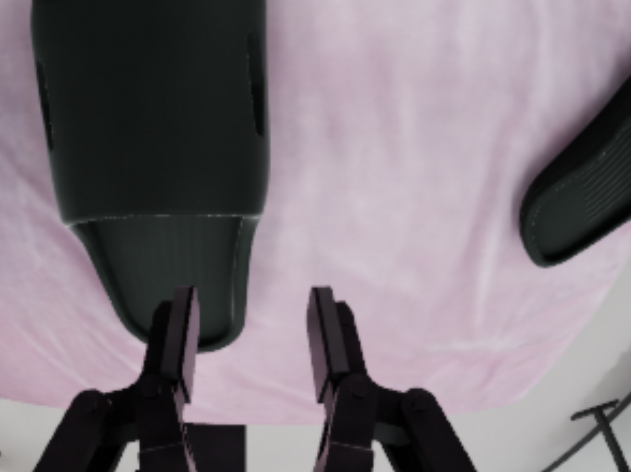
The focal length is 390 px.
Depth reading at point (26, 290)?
8.8 inches

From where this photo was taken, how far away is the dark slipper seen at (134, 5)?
4.3 inches

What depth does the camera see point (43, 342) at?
10.0 inches

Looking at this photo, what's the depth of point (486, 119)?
8.1 inches

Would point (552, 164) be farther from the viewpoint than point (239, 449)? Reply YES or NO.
NO

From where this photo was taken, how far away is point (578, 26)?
6.9 inches

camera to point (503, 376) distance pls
14.7 inches

